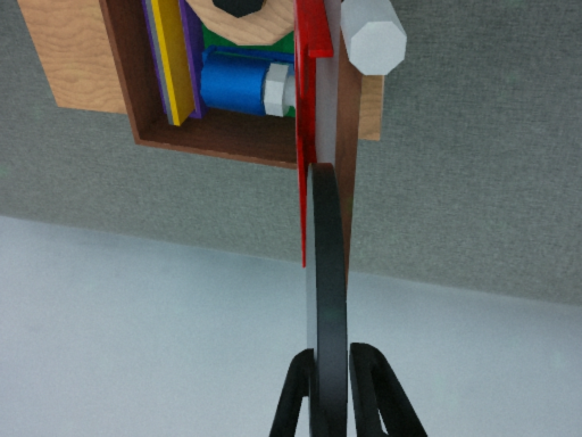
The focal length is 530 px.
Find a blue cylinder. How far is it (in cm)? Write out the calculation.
Pixel: (230, 74)
Opposite edges: (201, 76), (262, 87)
Apparent span = sqrt((262 - 201)^2 + (87 - 76)^2) = 62 px
Real span ≈ 3.4 cm
Distance from the camera = focal length * real span / apparent span = 530 * 3.4 / 62 = 29.1 cm
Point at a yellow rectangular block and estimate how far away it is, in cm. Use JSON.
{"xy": [173, 38], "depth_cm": 27.5}
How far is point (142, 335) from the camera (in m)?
0.741
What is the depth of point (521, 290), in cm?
53.7
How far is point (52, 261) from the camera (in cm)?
86.9
